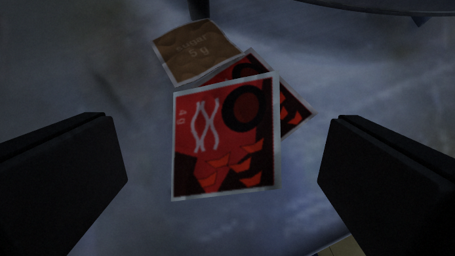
Find the depth of the spot at pixel 255,140. Answer: It's roughly 97mm from the lens.
Please state the horizontal and vertical adjustment that aligns the gripper's axis with the brown packet near 179,44. Answer: 29mm to the left and 39mm up.
Identify whether the end effector should move up or down in the wrist image to point at the spot at pixel 246,68. Answer: That's a move up.
How far should I advance the hand so its fingertips are level with the brown packet near 179,44? Answer: Approx. 70mm.
How far left/right must the TCP travel to sit in line with the red packet near 234,146? Answer: 5mm to the right, more or less.
